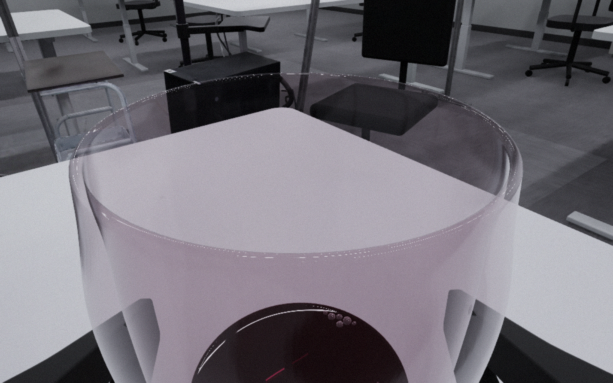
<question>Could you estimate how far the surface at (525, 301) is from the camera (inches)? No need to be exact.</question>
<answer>14 inches.</answer>
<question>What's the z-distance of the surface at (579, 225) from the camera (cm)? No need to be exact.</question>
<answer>175 centimetres.</answer>
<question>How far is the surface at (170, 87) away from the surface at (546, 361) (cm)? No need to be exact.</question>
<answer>185 centimetres.</answer>
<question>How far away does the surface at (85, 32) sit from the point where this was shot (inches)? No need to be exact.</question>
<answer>68 inches.</answer>
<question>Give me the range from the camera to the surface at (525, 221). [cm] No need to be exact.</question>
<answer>44 centimetres.</answer>
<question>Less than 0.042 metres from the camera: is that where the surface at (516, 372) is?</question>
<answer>Nope.</answer>
